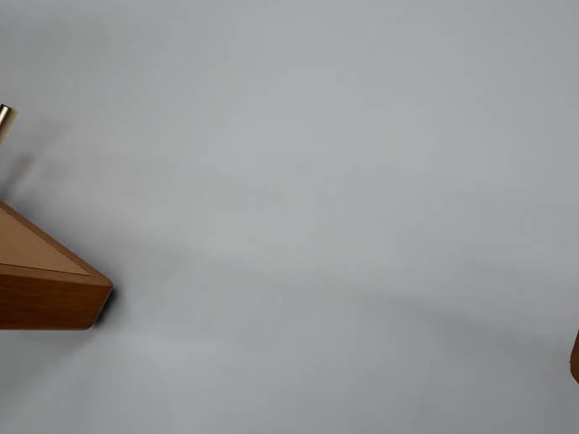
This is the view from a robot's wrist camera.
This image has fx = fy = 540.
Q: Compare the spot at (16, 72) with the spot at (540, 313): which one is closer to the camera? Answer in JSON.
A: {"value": "spot at (540, 313)"}
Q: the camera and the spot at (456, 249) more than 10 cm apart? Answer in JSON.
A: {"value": true}
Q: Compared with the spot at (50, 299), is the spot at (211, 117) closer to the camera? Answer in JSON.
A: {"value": false}
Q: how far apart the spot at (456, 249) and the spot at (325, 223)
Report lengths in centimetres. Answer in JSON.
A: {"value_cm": 4.8}
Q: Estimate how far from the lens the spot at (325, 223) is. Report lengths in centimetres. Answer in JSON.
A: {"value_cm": 20.3}
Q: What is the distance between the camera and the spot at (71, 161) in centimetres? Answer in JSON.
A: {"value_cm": 25.7}
